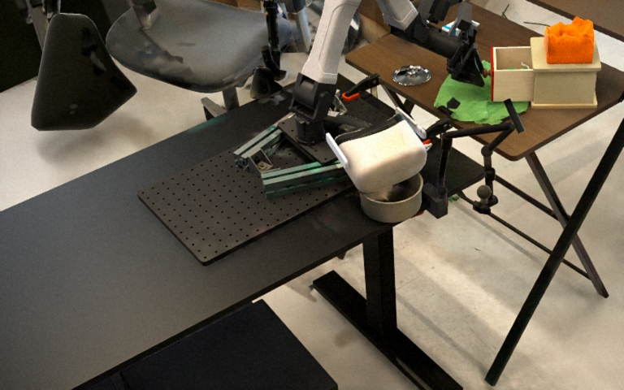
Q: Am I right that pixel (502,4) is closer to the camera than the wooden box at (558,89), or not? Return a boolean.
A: False
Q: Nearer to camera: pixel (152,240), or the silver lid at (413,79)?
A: Pixel (152,240)
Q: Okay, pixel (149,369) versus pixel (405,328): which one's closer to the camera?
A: Pixel (149,369)
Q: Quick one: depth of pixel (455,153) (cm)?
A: Roughly 203 cm
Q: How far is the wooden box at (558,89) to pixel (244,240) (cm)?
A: Roughly 83 cm
